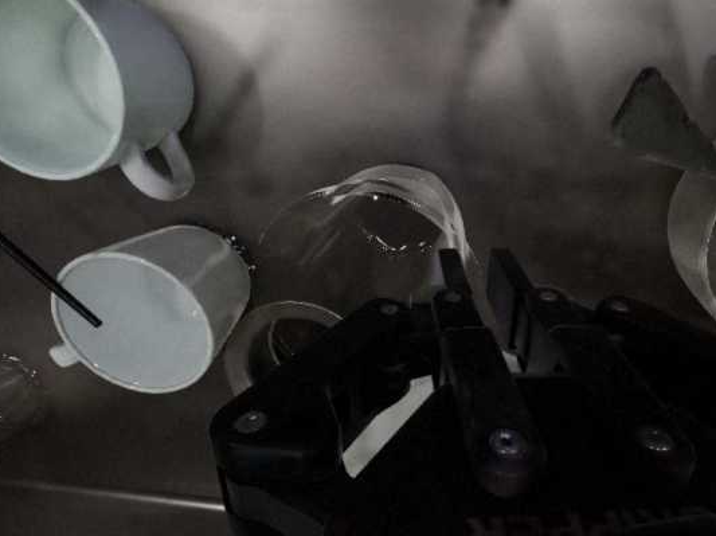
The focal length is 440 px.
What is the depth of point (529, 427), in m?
0.075
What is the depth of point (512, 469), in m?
0.067
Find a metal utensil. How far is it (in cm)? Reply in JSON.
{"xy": [669, 132], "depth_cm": 13.0}
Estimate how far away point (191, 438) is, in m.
0.353
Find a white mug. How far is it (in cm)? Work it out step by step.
Position in the image: (177, 320)
Edge pixels: (124, 240), (182, 388)
Span in the image = sqrt((182 - 124)^2 + (388 - 240)^2) = 159 px
Physical span ≈ 8.9 cm
Distance from the camera = focal length * physical span / span in the image = 440 * 8.9 / 159 = 24.6 cm
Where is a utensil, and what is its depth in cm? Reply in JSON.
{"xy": [0, 241], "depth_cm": 21.9}
